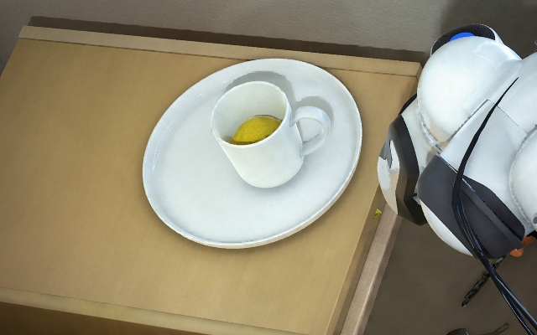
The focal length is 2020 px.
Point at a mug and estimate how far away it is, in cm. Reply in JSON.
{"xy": [284, 145], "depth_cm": 225.9}
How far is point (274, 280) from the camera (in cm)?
225.0
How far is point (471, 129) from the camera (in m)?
1.70
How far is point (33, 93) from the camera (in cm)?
251.8
